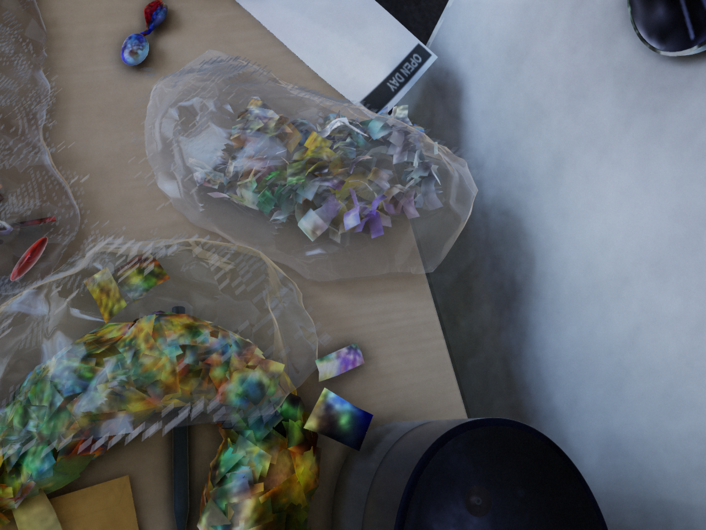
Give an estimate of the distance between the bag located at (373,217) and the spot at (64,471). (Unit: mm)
230 millimetres
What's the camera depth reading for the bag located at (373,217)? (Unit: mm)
357 millimetres
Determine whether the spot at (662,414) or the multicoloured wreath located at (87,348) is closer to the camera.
the multicoloured wreath located at (87,348)
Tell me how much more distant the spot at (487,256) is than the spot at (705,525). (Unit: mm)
189 millimetres
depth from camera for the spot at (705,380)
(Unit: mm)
307 millimetres
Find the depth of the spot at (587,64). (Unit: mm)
349 millimetres
